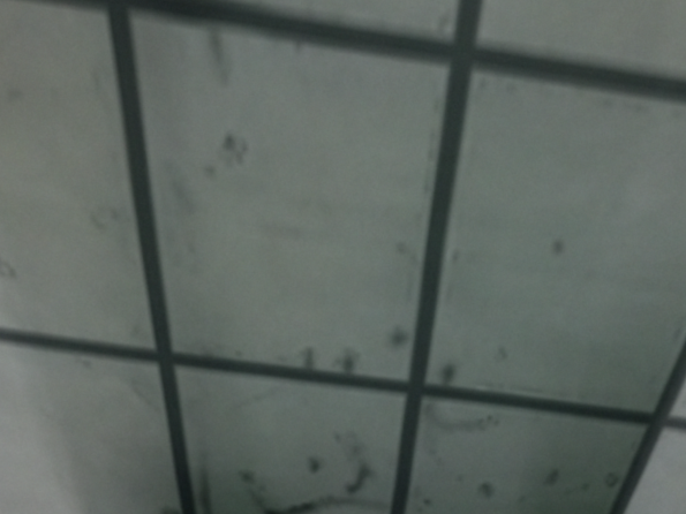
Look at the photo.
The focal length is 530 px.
1. Give me the depth of the surface at (620, 100). Reply in plain English.
In camera coordinates, the surface at (620, 100) has a depth of 0.060 metres.
2. What is the distance between the camera and the surface at (361, 211)? Reply in plain English.
Judging by eye, the surface at (361, 211) is 0.072 metres from the camera.
3. How long would a straight line from the surface at (532, 405) to the surface at (196, 354) be? Reply in plain English.
The real-world distance between the surface at (532, 405) and the surface at (196, 354) is approximately 0.053 metres.
4. what depth is the surface at (187, 271) at
Reply in plain English.
The surface at (187, 271) lies at roughly 0.080 metres from the camera.
5. Estimate depth: the surface at (392, 101). Reply in plain English.
The camera is separated from the surface at (392, 101) by 0.066 metres.
6. The surface at (583, 332) is how far from the camera? Reply in plain English.
The surface at (583, 332) sits 0.071 metres from the camera.
